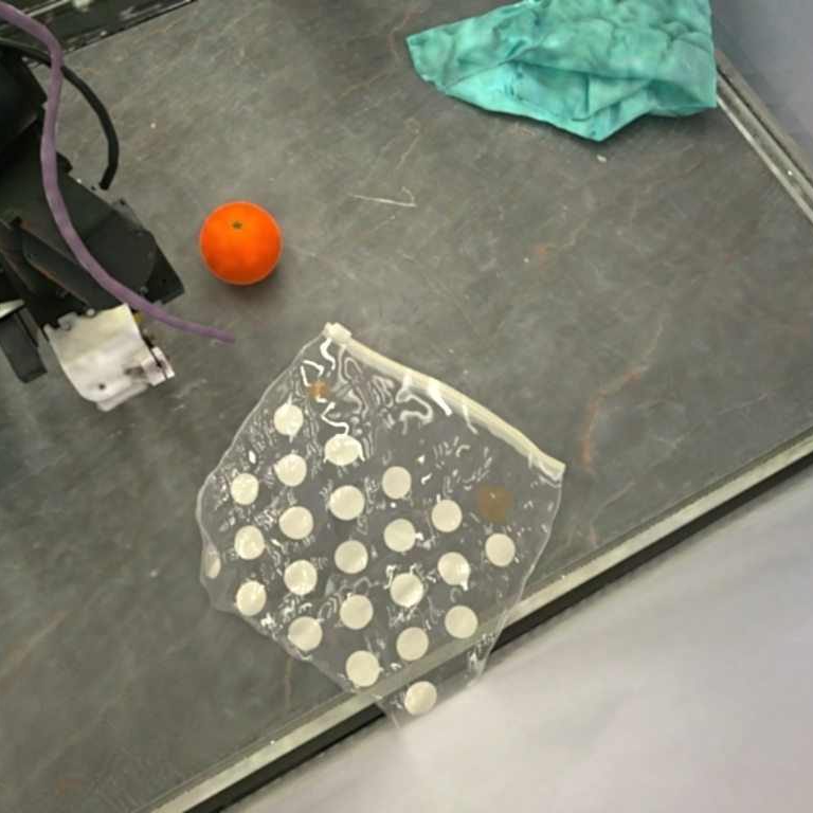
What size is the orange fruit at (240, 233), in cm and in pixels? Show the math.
True span ~ 7.4 cm
Endpoints: (240, 202), (240, 283)
Apparent span = 283 - 202 = 81 px
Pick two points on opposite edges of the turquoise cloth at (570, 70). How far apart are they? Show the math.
True span ~ 30.3 cm
Endpoints: (416, 70), (715, 70)
Apparent span = 715 - 416 = 299 px
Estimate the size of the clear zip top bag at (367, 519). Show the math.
True span ~ 28.7 cm
Endpoints: (236, 434), (511, 612)
Apparent span = sqrt((511 - 236)**2 + (612 - 434)**2) = 328 px
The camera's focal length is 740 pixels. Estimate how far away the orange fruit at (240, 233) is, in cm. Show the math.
Depth = focal length * true span / apparent span = 740 * 7.4 / 81 = 67.6 cm
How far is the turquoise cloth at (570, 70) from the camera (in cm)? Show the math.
Depth = focal length * true span / apparent span = 740 * 30.3 / 299 = 75.0 cm
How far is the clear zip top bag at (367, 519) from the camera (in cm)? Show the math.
Depth = focal length * true span / apparent span = 740 * 28.7 / 328 = 64.8 cm
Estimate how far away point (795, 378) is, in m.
0.712
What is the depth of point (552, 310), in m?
0.728
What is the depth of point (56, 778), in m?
0.609
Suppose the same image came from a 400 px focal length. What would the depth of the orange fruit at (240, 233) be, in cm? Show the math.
Depth = focal length * true span / apparent span = 400 * 7.4 / 81 = 36.5 cm
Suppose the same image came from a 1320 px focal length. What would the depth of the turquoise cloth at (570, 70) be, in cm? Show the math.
Depth = focal length * true span / apparent span = 1320 * 30.3 / 299 = 133.8 cm
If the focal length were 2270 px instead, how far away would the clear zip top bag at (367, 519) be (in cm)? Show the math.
Depth = focal length * true span / apparent span = 2270 * 28.7 / 328 = 198.6 cm
